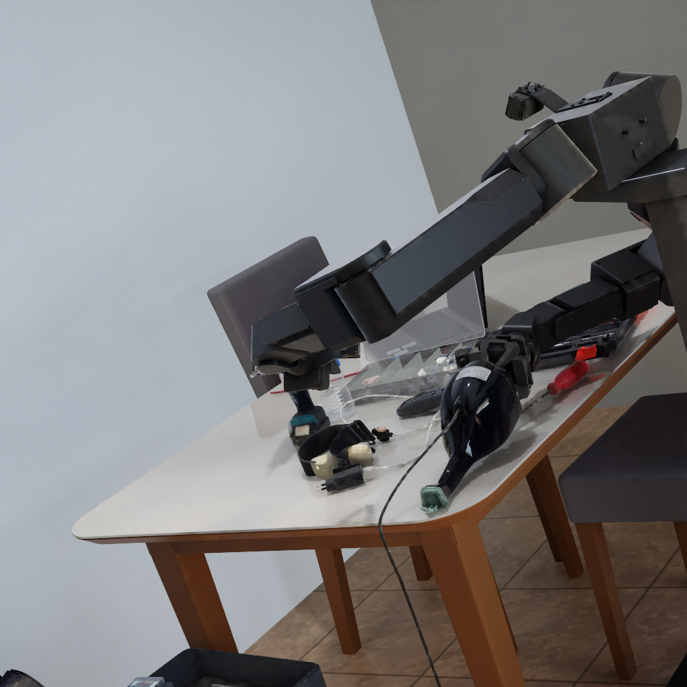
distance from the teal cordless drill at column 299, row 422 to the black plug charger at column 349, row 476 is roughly thirty-four centimetres
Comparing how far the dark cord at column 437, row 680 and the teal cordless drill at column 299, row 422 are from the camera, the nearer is the dark cord.
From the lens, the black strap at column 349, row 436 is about two hundred forty-four centimetres away.
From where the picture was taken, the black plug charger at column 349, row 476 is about two hundred thirty centimetres away.
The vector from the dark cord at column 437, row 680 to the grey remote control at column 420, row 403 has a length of fifty-seven centimetres.
